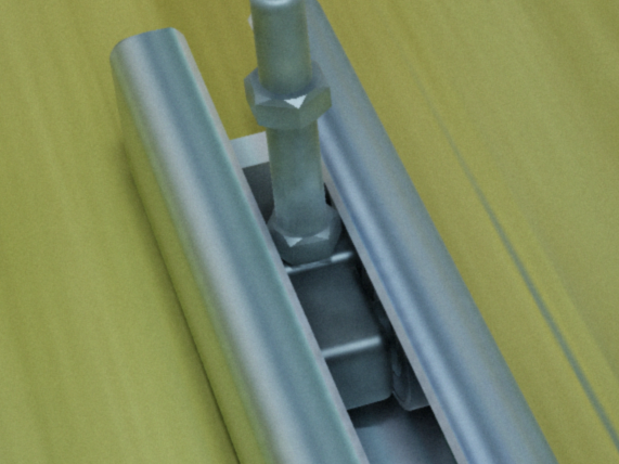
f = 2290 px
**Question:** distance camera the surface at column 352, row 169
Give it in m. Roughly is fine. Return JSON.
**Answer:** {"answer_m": 0.49}

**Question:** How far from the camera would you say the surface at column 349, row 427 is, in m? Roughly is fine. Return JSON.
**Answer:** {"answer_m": 0.44}

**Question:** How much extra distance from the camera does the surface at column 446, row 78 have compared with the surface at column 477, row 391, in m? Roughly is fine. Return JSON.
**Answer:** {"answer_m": 0.14}

